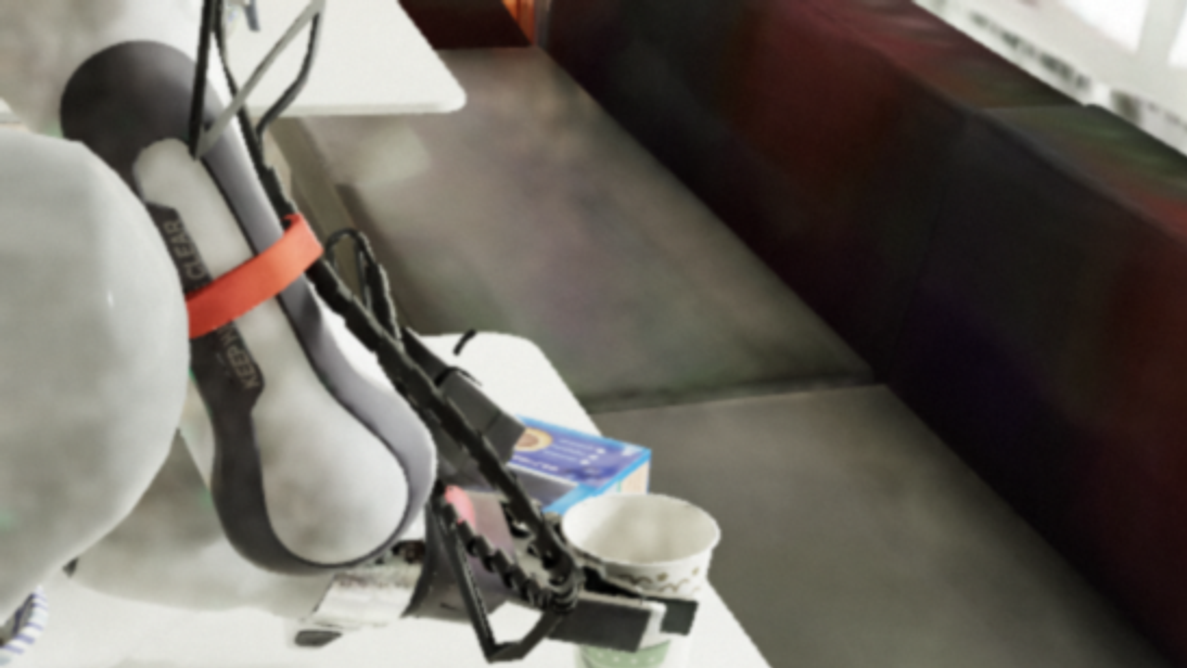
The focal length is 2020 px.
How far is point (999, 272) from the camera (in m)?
2.06
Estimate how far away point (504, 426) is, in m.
1.00
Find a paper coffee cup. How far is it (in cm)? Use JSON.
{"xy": [658, 536], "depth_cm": 117.9}
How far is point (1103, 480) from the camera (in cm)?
187.0
